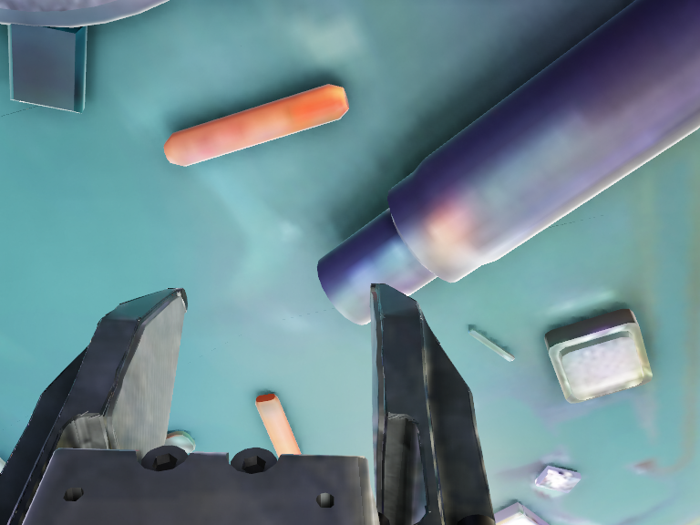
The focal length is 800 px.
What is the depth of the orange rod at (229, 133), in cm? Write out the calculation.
True span ≈ 4.8 cm
Opposite edges: (165, 153), (347, 97)
Apparent span = √((347 - 165)² + (153 - 97)²) = 190 px
Depth = focal length × true span / apparent span = 800 × 4.8 / 190 = 20.2 cm
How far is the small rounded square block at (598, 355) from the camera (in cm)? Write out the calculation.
True span ≈ 2.8 cm
Opposite edges: (554, 369), (643, 343)
Apparent span = √((643 - 554)² + (369 - 343)²) = 93 px
Depth = focal length × true span / apparent span = 800 × 2.8 / 93 = 24.1 cm
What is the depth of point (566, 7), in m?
0.19
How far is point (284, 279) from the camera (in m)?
0.24
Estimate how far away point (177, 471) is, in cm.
8.5
